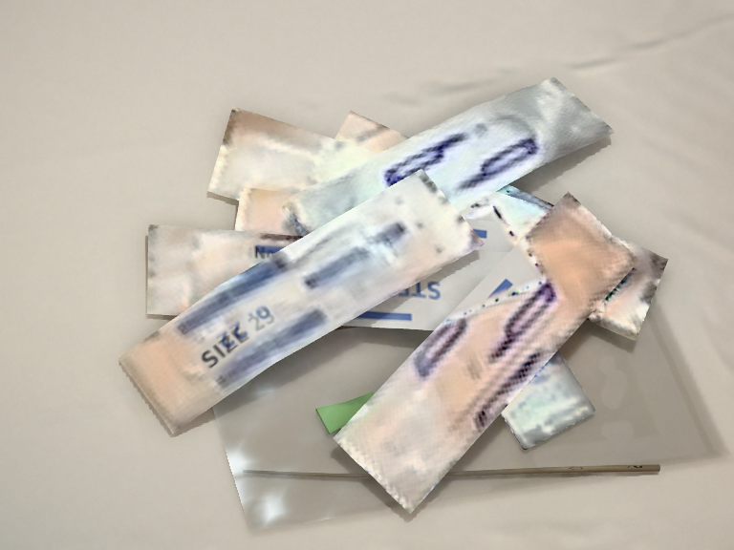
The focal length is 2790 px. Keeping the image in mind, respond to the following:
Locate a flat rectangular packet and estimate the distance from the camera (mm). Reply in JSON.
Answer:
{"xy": [418, 402], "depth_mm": 676}

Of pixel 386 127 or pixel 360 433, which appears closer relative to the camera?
pixel 360 433

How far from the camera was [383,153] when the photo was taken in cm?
71.0

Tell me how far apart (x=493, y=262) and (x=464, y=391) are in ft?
0.127

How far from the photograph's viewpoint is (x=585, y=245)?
0.705 m

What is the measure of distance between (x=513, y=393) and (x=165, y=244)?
93 mm

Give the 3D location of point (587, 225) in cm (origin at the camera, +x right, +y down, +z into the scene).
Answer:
(5.6, -1.3, 70.7)

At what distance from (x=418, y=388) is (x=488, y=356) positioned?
0.80 inches

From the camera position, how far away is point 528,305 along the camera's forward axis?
27.28 inches

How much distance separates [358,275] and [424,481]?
54mm

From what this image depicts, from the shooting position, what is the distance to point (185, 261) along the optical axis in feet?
2.251

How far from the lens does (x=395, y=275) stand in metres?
0.687

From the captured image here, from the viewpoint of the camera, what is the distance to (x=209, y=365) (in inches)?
26.38

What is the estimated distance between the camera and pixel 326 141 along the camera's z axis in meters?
0.711

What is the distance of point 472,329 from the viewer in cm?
68.6

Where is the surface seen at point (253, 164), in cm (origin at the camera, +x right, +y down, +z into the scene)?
(-2.9, -2.8, 70.4)
